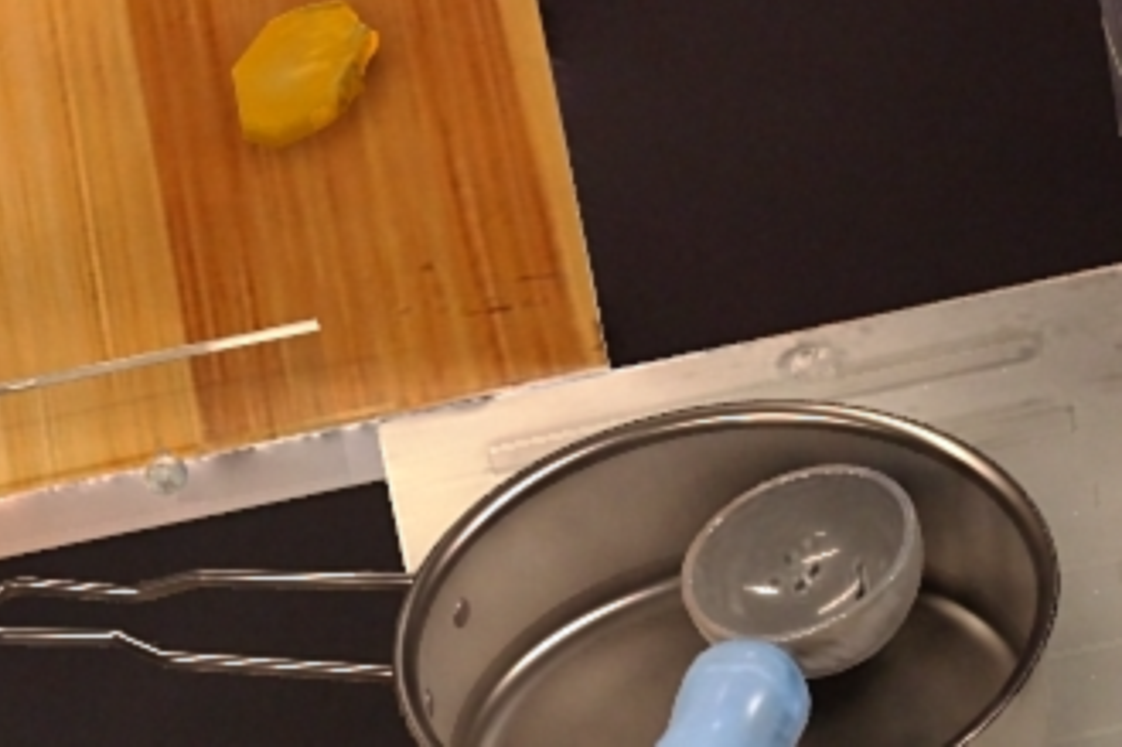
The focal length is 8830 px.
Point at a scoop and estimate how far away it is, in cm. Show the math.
Pixel: (803, 578)
Edge pixels: (682, 594), (898, 627)
Size in pixels = √((898 − 682)² + (627 − 594)²) = 219 px
True size ≈ 3.3 cm
Distance from the camera = focal length × true size / size in pixels = 8830 × 3.3 / 219 = 133.1 cm
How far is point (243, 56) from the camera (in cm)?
145.8
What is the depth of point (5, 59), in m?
1.477
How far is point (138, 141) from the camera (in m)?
1.451
